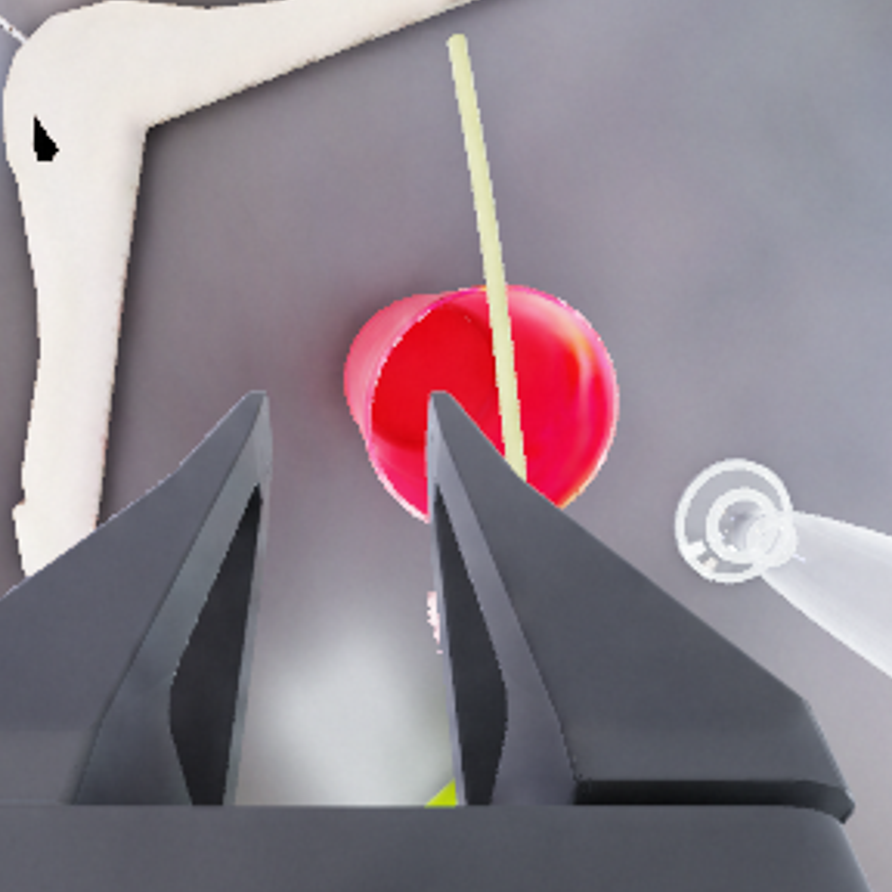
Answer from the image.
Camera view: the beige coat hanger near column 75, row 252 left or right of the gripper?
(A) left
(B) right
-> (A)
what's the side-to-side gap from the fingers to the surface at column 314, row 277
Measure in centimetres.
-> left 1.6 centimetres
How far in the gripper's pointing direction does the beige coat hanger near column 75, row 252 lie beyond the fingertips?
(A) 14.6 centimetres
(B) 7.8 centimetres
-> (A)
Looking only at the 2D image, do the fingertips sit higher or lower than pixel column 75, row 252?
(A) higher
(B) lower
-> (B)
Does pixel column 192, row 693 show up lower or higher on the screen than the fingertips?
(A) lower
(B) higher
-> (A)
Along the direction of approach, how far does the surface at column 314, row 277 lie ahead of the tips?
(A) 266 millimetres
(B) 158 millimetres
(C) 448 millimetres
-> (B)
